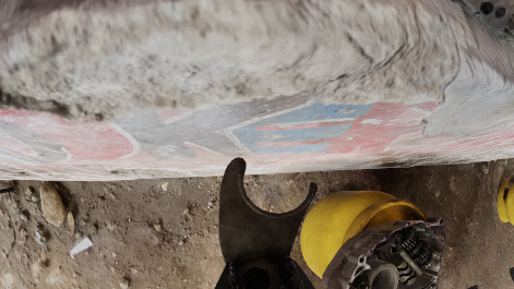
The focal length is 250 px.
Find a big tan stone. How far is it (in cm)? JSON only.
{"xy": [50, 199], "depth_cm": 57.5}
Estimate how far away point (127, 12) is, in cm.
10.6
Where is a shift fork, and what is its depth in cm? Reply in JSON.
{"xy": [253, 226], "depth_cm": 9.9}
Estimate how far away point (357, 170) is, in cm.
72.2
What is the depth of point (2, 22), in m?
0.09
